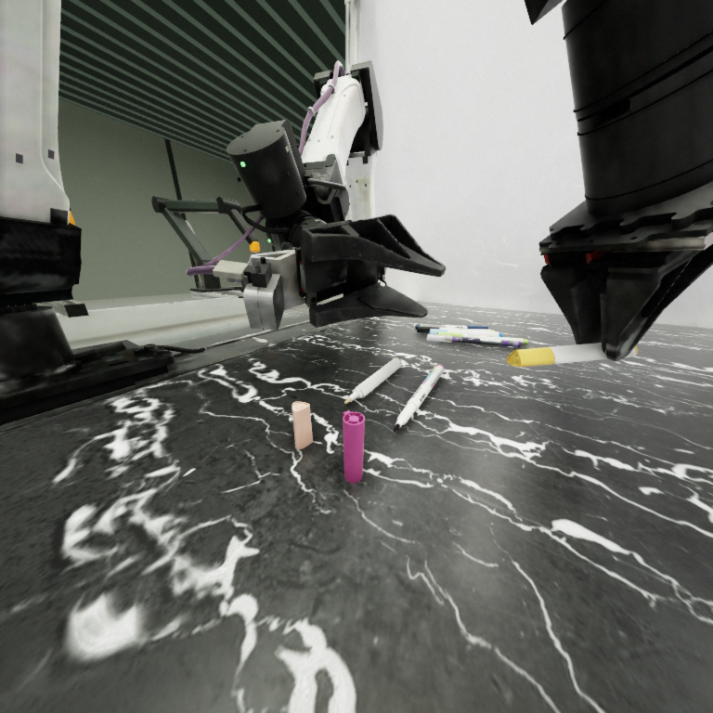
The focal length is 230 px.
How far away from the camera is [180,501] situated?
122mm

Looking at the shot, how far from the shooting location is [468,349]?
1.184 ft

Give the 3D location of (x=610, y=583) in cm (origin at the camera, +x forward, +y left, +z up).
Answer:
(9.3, -10.1, -9.0)

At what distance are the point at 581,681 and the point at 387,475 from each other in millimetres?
89

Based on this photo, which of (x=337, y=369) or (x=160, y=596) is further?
(x=337, y=369)

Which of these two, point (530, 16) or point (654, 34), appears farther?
point (530, 16)

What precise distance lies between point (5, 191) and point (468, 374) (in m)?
0.396

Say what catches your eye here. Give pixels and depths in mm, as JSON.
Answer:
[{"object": "light brown pen cap", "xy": [304, 413], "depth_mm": 151}, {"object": "yellow pen cap", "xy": [536, 355], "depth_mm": 160}, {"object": "white pen", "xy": [596, 350], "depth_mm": 176}, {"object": "magenta pen cap", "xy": [355, 444], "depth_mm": 123}]

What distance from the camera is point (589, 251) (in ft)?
0.480

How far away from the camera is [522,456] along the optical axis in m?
0.156

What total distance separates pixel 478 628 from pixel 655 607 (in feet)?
0.227

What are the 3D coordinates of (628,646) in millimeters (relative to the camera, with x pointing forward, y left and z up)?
(78, -90, -96)

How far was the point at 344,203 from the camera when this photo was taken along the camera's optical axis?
12.33 inches

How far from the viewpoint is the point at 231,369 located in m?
0.274

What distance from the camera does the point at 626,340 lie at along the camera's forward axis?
0.551 ft

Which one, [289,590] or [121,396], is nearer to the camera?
[289,590]

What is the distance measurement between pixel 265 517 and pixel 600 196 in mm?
262

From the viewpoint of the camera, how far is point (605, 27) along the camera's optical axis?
0.103 meters
